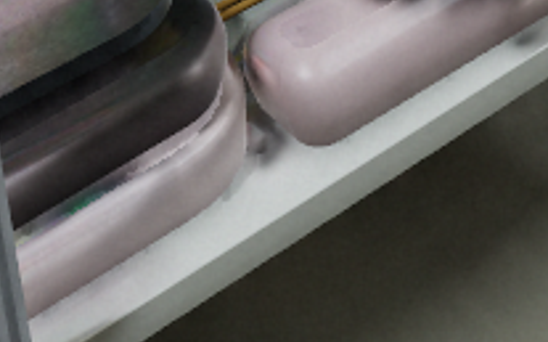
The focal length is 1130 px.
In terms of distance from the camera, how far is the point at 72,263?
26.58 inches

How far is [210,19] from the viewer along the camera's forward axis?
0.686 metres

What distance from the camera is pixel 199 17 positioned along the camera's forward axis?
2.239 ft

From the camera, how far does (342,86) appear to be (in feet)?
2.363

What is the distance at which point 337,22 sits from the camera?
0.736 metres

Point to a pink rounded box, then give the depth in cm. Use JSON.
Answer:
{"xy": [411, 22], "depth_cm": 73.7}

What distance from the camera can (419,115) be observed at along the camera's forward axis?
756mm

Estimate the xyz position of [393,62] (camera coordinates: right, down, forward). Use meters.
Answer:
(0.078, -0.071, 0.734)

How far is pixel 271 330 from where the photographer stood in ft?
4.926

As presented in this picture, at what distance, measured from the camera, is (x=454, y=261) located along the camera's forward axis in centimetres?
153.3
